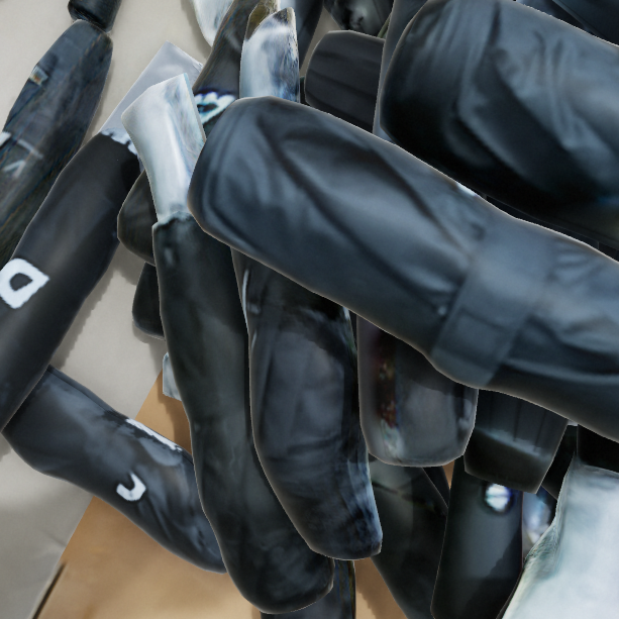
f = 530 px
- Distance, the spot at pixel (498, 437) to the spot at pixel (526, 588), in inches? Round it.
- Roughly 2 inches
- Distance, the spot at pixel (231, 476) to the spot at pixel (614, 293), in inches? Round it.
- Roughly 8 inches
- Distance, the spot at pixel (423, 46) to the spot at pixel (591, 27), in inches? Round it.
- Roughly 3 inches
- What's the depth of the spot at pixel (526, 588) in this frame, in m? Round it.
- Roughly 0.21 metres
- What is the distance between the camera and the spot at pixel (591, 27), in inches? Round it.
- Roughly 8 inches
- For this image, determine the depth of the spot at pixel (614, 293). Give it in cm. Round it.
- Roughly 16 centimetres
